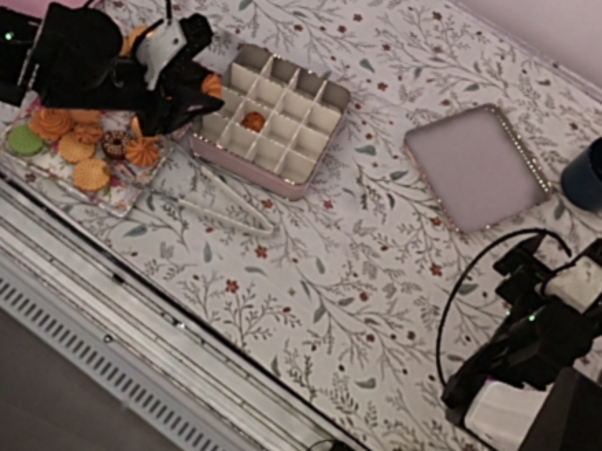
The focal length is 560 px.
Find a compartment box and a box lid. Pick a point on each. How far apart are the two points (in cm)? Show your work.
Compartment box: at (290, 132), depth ≈ 83.3 cm
Box lid: at (483, 172), depth ≈ 88.1 cm
Difference in the image plane ≈ 30.7 cm
Depth difference = 88.1 - 83.3 = 4.8 cm
Distance = sqrt(difference in the image plane^2 + depth difference^2) = sqrt(30.7^2 + 4.8^2) = 31.1 cm
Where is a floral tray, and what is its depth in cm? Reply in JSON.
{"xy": [43, 163], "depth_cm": 78.0}
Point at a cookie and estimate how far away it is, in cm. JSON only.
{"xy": [65, 150], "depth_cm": 78.1}
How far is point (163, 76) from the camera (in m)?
0.632
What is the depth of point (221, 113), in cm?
85.3
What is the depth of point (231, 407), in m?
0.696
